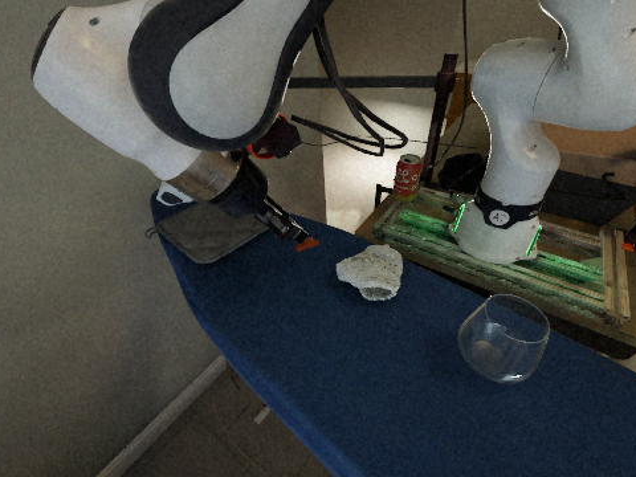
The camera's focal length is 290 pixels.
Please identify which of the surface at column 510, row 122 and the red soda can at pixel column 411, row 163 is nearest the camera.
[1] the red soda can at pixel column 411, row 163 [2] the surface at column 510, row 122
2
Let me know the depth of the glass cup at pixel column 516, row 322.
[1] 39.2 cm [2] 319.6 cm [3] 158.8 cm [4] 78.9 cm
1
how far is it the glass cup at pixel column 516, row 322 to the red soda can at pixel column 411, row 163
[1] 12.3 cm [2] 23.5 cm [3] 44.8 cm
3
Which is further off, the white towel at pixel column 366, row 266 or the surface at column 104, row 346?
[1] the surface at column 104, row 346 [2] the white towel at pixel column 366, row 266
1
